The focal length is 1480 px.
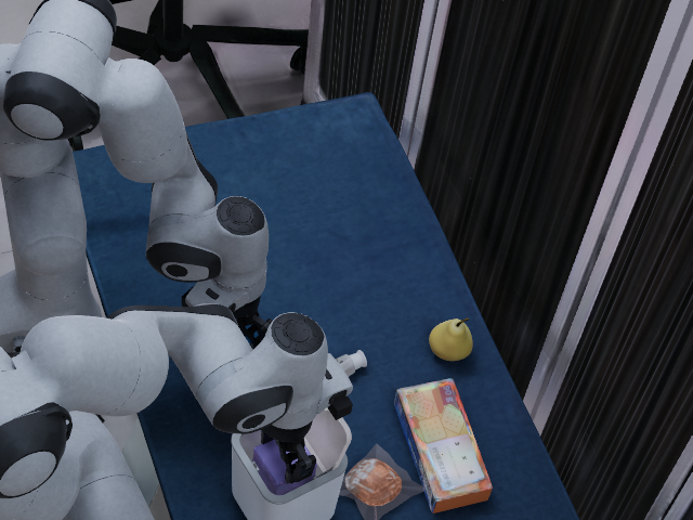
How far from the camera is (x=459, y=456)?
2.328 meters

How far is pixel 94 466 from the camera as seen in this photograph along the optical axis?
73.46 inches

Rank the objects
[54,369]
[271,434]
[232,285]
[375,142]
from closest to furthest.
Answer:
1. [54,369]
2. [271,434]
3. [232,285]
4. [375,142]

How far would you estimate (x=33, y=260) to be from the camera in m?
2.095

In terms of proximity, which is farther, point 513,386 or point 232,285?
point 513,386

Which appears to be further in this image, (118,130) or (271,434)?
(271,434)

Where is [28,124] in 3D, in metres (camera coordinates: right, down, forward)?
(-0.394, -0.169, 1.841)

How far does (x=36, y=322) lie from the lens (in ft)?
7.666

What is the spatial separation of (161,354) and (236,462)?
498 mm

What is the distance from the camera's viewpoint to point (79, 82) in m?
1.849

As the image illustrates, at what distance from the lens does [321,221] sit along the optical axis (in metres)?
2.623

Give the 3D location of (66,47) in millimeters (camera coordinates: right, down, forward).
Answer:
(-349, -265, 1851)

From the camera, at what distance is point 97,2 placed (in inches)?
75.11

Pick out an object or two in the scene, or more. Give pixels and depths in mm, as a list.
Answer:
- yellow pear [446, 343]: 2424 mm
- brown bread [370, 495]: 2301 mm

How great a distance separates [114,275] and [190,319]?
25.32 inches

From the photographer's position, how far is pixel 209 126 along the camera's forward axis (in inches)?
107.27

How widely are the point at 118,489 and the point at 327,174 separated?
96.4 centimetres

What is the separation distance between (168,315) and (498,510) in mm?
734
